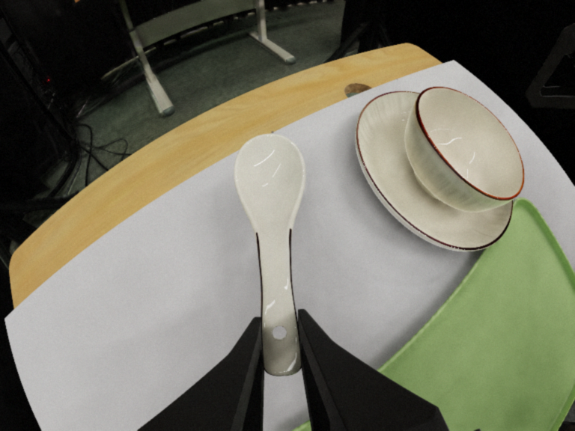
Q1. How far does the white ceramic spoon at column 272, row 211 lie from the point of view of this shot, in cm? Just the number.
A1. 14.3

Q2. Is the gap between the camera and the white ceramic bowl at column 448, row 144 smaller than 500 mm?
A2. Yep.

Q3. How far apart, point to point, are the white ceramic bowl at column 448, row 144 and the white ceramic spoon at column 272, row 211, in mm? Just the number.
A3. 198

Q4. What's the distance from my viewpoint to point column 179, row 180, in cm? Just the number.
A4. 24.4

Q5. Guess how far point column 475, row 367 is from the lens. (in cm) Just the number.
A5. 14.7

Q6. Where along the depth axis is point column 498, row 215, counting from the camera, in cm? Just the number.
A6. 18.7

